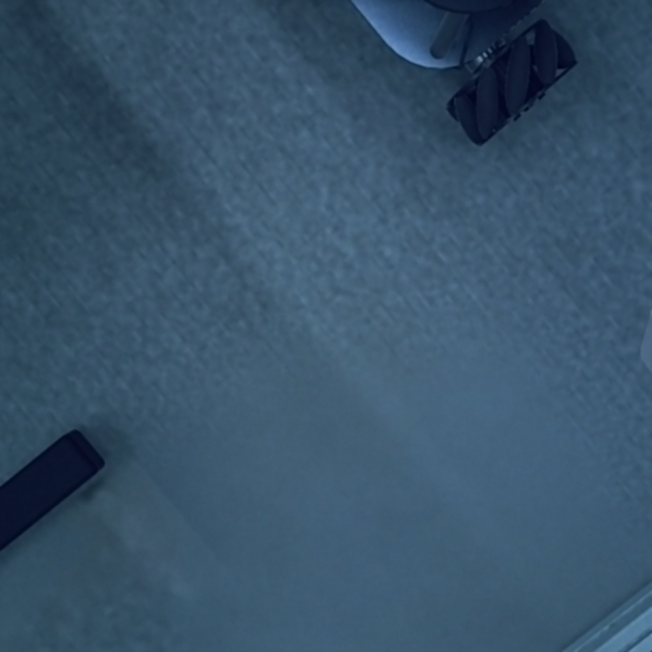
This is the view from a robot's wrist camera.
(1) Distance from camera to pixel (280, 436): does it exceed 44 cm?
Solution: yes
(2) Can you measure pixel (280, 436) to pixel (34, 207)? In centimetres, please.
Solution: 43.6 cm
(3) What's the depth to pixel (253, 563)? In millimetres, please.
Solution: 980 mm
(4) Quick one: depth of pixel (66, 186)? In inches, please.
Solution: 37.3 in
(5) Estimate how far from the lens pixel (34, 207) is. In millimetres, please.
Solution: 948 mm
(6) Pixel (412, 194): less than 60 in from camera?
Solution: yes
